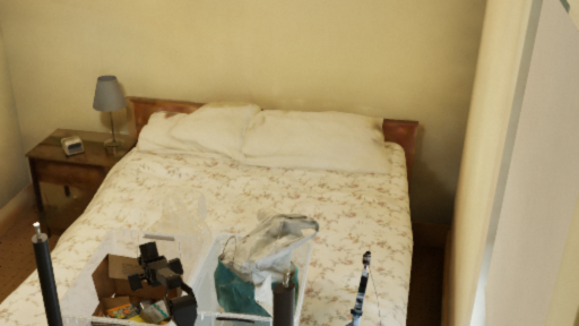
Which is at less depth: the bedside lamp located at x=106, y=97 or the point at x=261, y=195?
the point at x=261, y=195
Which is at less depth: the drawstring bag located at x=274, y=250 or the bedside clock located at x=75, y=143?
the drawstring bag
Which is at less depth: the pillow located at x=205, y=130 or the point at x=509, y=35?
the point at x=509, y=35
